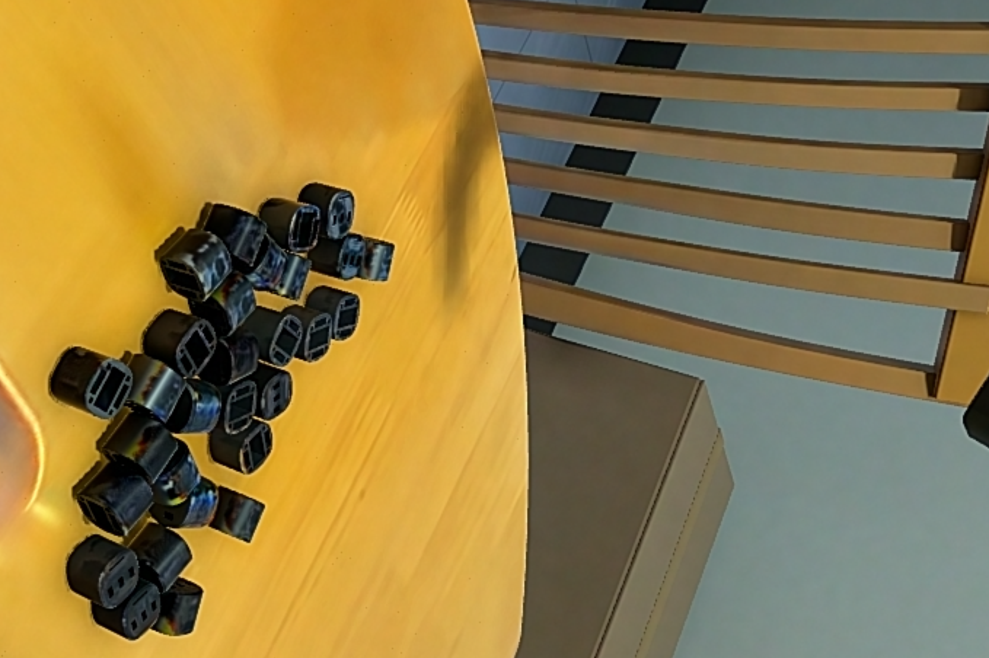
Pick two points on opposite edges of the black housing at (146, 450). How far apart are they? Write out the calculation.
Actual span ~ 1.7 cm
Edges: (115, 429), (167, 464)
Apparent span = sqrt((167 - 115)**2 + (464 - 429)**2) = 63 px
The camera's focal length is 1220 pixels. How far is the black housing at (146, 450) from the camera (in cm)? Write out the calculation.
Depth = focal length * actual span / apparent span = 1220 * 1.7 / 63 = 32.9 cm
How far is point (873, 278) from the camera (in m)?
0.98
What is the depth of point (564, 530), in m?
1.60
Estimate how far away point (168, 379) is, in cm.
32.2
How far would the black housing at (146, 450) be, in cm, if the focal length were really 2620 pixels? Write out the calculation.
Depth = focal length * actual span / apparent span = 2620 * 1.7 / 63 = 70.7 cm
